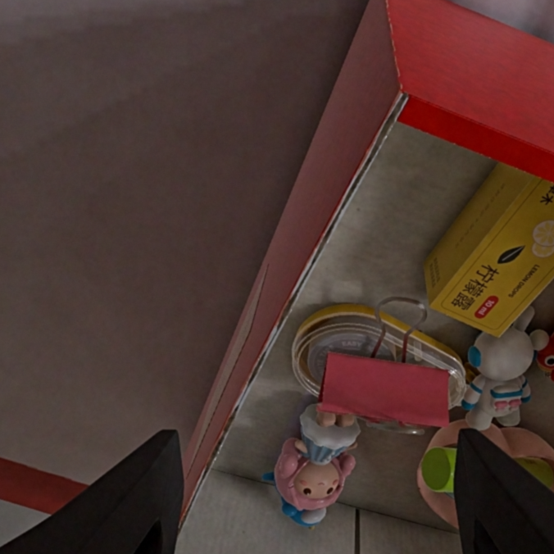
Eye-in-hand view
- Range to the pink binder clip seen at (401, 397)?
- Somewhere near 24.3 centimetres.
- Estimate the distance between the camera and the spot at pixel (508, 388).
- I'd estimate 25.0 centimetres.
- Estimate, in the real 3D scene, the distance from the spot at pixel (116, 457) to the pink binder clip seen at (401, 397).
- roughly 20.2 centimetres
- Is the spot at pixel (242, 263) at less than 50 centimetres from the camera?
- Yes
- How far does the camera sit from the spot at pixel (506, 377)?
- Looks like 24.8 centimetres.
- Can you tell me whether the spot at pixel (116, 457) or the spot at pixel (203, 93) is closer to the camera?
- The spot at pixel (203, 93) is closer to the camera.
